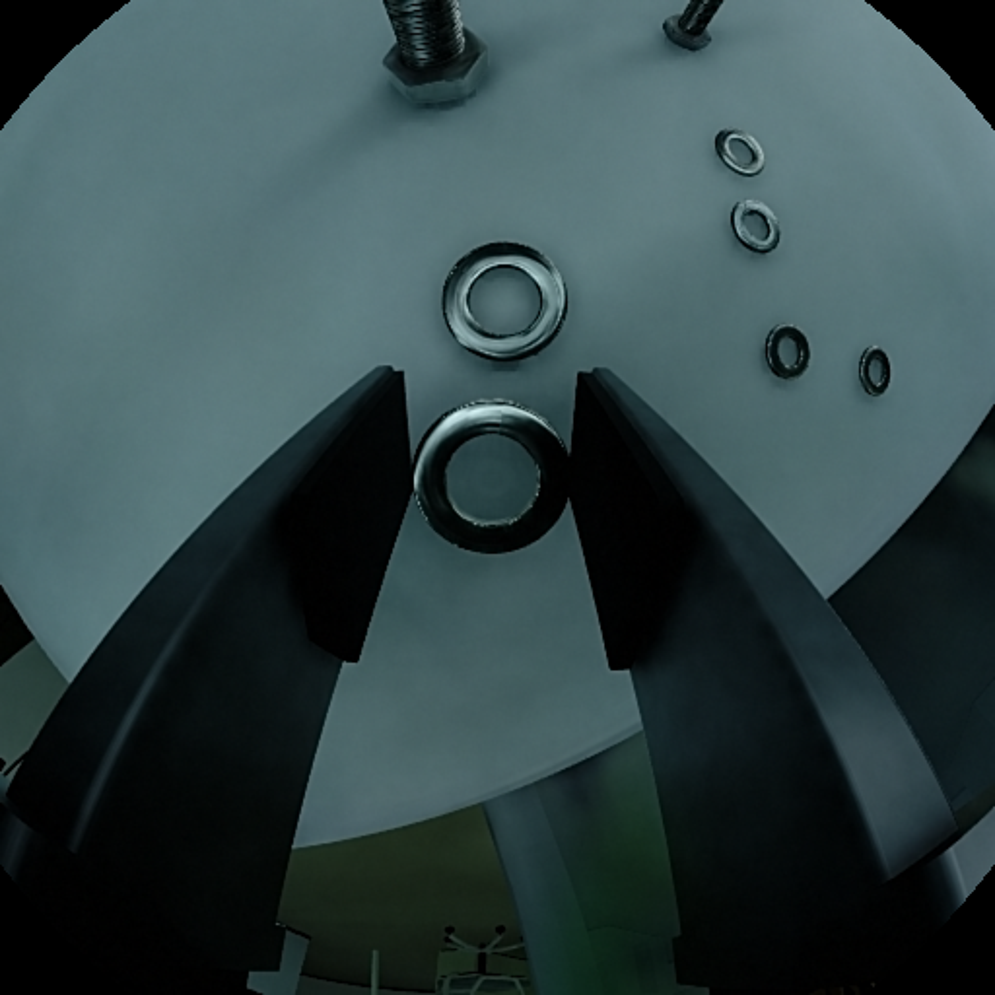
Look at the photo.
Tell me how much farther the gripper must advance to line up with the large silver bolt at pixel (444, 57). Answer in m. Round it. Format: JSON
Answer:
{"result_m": 0.04}
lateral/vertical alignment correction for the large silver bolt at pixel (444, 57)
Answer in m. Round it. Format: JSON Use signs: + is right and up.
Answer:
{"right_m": -0.01, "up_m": 0.11}
